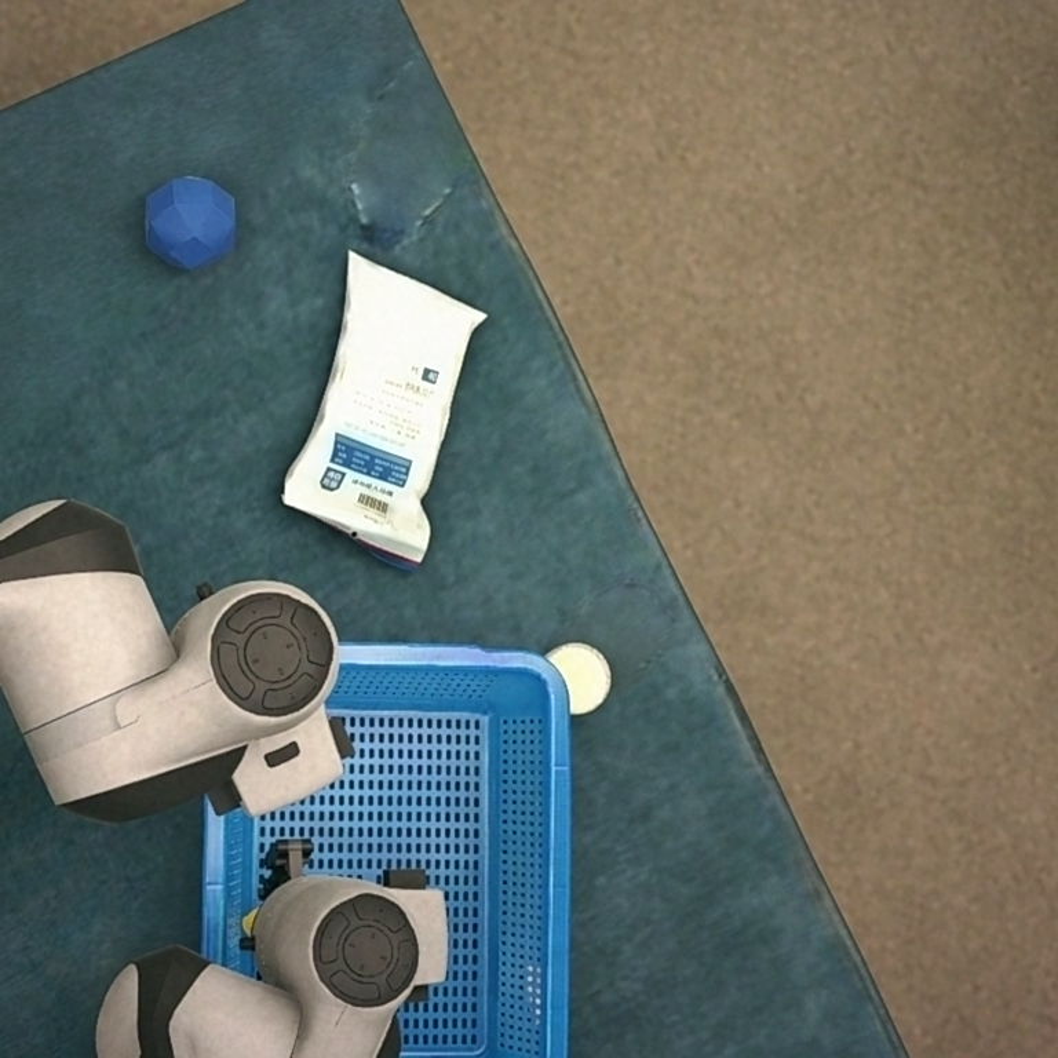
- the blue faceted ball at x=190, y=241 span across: 0.07 meters
